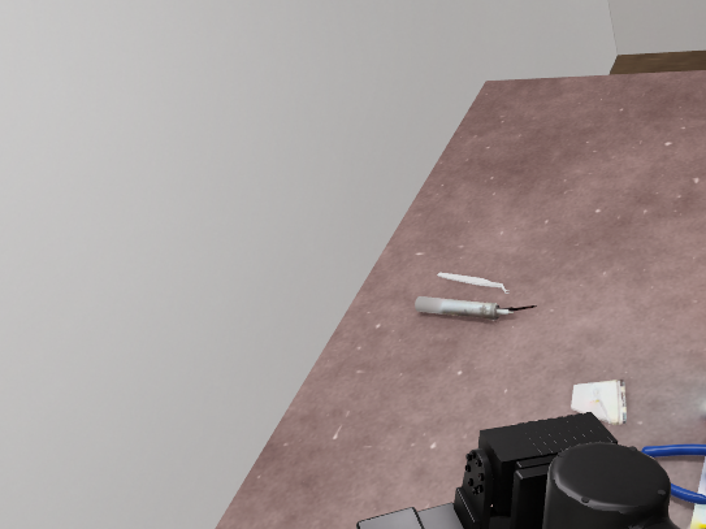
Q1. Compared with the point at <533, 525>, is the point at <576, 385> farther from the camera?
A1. yes

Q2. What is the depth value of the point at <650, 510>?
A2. 62.8 centimeters

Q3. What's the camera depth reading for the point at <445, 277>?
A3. 140.0 centimeters

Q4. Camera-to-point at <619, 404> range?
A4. 112.5 centimeters

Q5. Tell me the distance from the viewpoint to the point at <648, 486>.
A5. 64.3 centimeters

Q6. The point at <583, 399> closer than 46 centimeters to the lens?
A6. no

